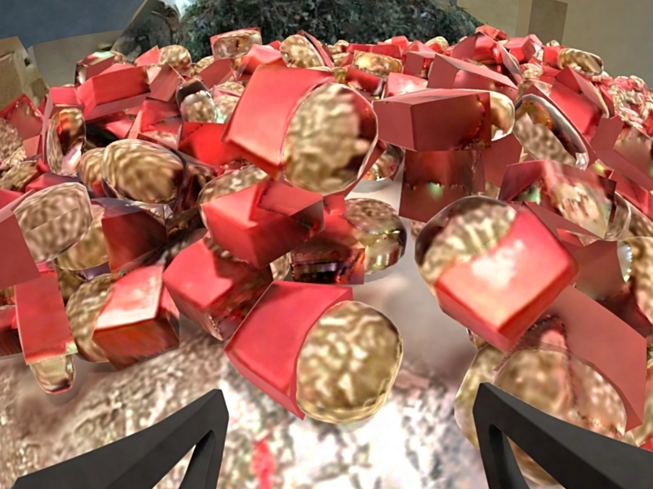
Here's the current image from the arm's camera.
Question: does the gripper need to shift left to line up with point (106, 323)
Answer: Yes

Question: does the gripper need to shift left to line up with point (233, 194)
Answer: Yes

Question: does the gripper need to shift left to line up with point (28, 219)
Answer: Yes

Question: Would moving the gripper 64 mm in its pointing direction leave it still before point (233, 194)?
Answer: Yes

